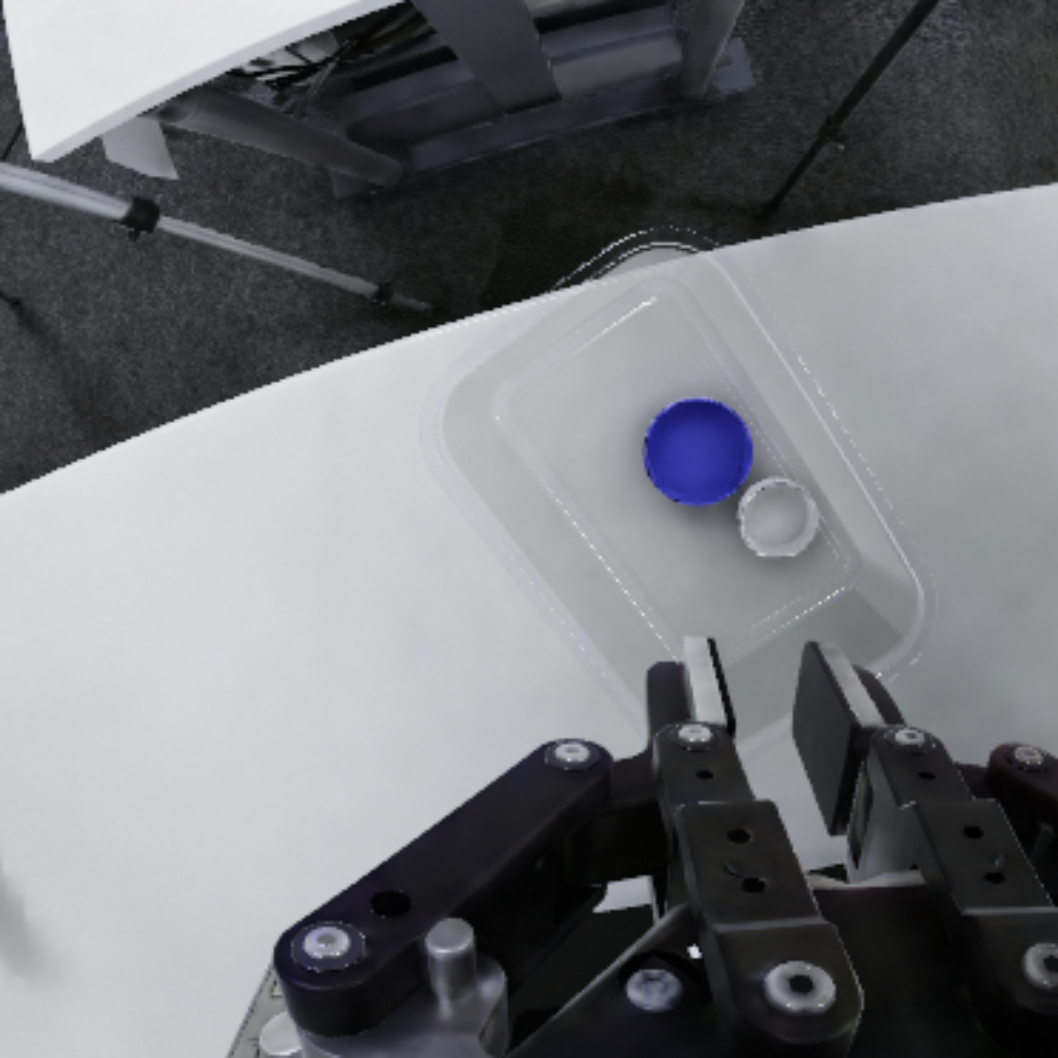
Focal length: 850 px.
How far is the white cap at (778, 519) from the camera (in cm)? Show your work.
Real size ~ 3.0 cm
Opposite edges: (778, 479), (778, 558)
Size in pixels = 558 - 479 = 79 px
Distance from the camera = focal length * real size / size in pixels = 850 * 3.0 / 79 = 32.3 cm
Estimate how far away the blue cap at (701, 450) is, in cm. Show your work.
Real size ~ 4.1 cm
Opposite edges: (642, 450), (752, 450)
Size in pixels = 752 - 642 = 110 px
Distance from the camera = focal length * real size / size in pixels = 850 * 4.1 / 110 = 31.7 cm
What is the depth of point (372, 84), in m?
0.97
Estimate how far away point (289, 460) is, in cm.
32.6
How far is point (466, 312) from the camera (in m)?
1.17
